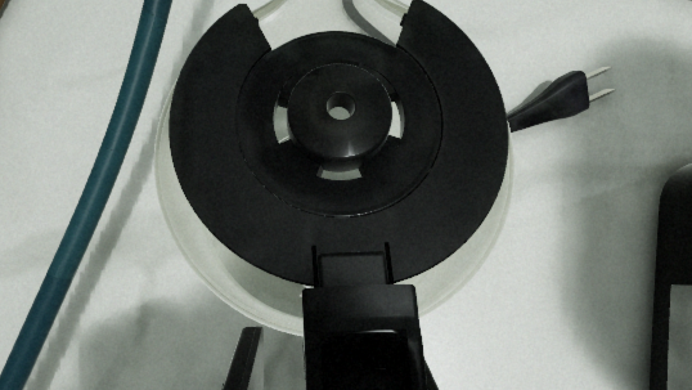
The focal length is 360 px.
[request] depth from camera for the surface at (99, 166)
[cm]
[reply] 11.9 centimeters.
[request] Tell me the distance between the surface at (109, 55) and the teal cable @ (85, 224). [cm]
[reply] 13.1 centimeters.
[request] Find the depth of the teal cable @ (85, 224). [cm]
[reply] 11.9 centimeters.
